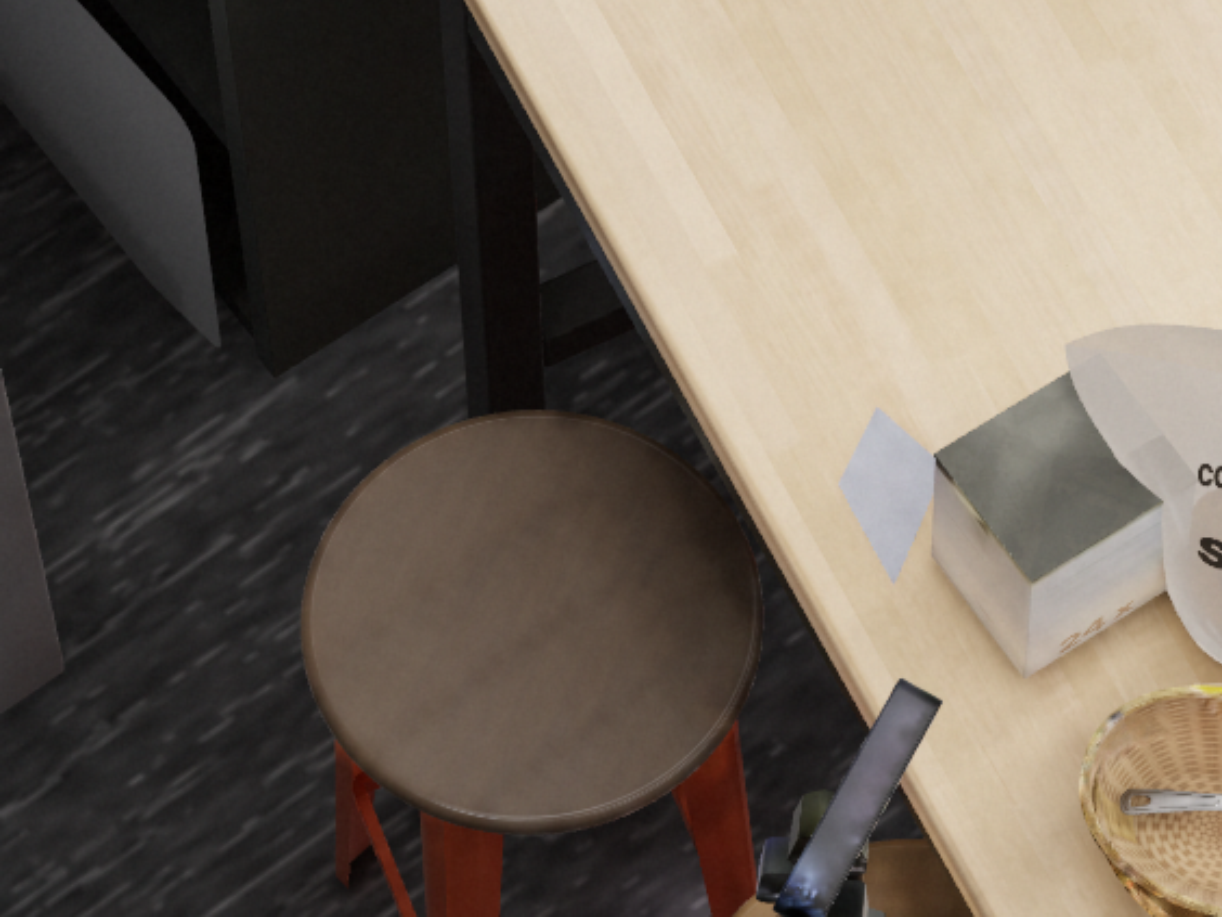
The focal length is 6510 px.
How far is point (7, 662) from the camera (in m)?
5.36
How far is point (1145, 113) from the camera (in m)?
4.65
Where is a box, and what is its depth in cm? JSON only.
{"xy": [1071, 575], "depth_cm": 433.3}
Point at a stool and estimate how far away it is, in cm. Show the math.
Position in the image: (573, 545)
Opposite edges: (303, 663), (757, 663)
Span in pixels = 757 - 303 = 454 px
Physical span: about 33.2 cm
Depth = focal length * physical span / span in pixels = 6510 * 33.2 / 454 = 476.1 cm
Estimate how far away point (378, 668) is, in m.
4.76
